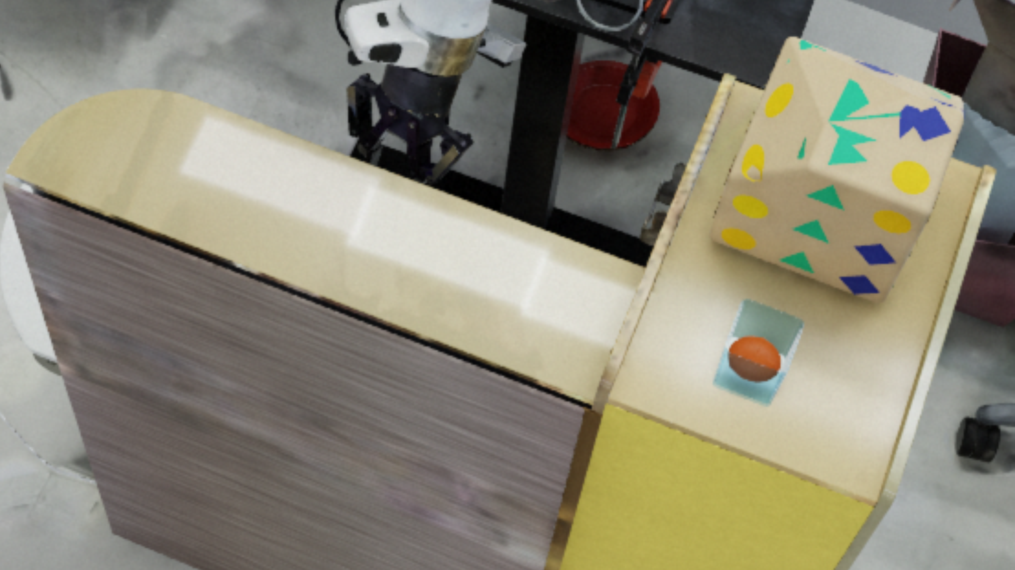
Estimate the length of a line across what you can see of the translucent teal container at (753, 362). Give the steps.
Actual size ≈ 9.1 cm
Endpoints: (741, 397), (774, 309)
Apparent size = √((774 − 741)² + (397 − 309)²) = 94 px
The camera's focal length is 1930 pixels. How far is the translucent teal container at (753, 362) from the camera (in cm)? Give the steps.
Distance from the camera = focal length × actual size / apparent size = 1930 × 9.1 / 94 = 186.8 cm
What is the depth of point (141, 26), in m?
3.186
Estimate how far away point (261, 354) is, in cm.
199.3
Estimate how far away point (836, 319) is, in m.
1.823
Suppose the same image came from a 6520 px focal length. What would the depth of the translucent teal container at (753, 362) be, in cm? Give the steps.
Distance from the camera = focal length × actual size / apparent size = 6520 × 9.1 / 94 = 631.2 cm
